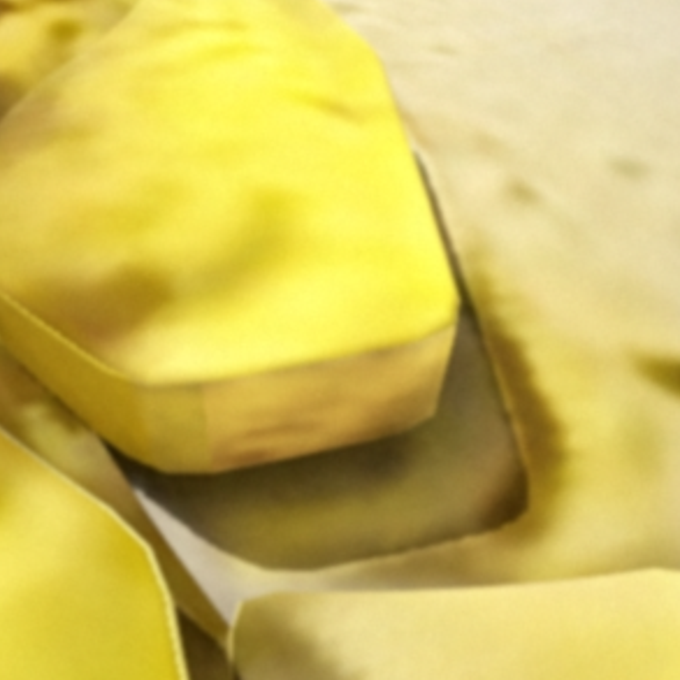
the yellow chunk near <254, 323> depth from viewpoint: 50 mm
camera depth of pixel <367, 5>: 128 mm
which nearer pixel <551, 305> or pixel <10, 546>: Pixel <10, 546>
